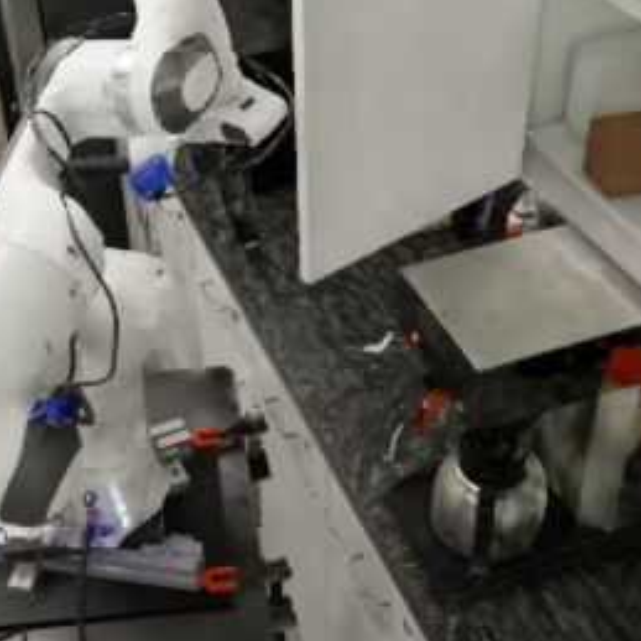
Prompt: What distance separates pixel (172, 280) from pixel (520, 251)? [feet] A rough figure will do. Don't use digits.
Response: Two feet

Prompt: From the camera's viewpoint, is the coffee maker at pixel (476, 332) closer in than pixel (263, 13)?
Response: Yes

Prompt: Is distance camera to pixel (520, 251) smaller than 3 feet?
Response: No

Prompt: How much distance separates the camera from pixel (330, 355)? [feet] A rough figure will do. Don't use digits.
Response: Seven feet

